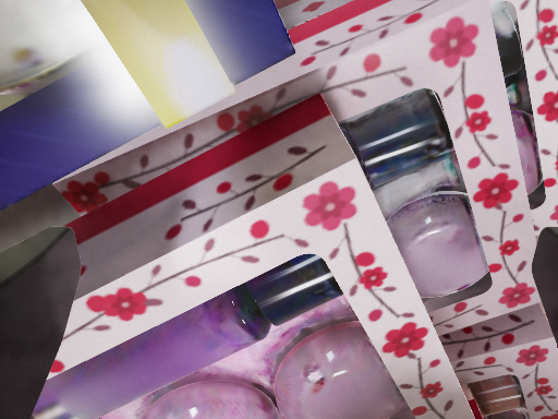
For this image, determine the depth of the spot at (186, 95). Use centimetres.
Somewhere near 13.9 centimetres.
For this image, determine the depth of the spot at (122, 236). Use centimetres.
Somewhere near 18.7 centimetres.
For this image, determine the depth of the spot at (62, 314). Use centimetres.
Somewhere near 10.1 centimetres.
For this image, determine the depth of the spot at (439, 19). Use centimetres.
Somewhere near 18.7 centimetres.
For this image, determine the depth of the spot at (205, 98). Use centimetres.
Somewhere near 14.1 centimetres.
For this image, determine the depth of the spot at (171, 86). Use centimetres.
Somewhere near 13.7 centimetres.
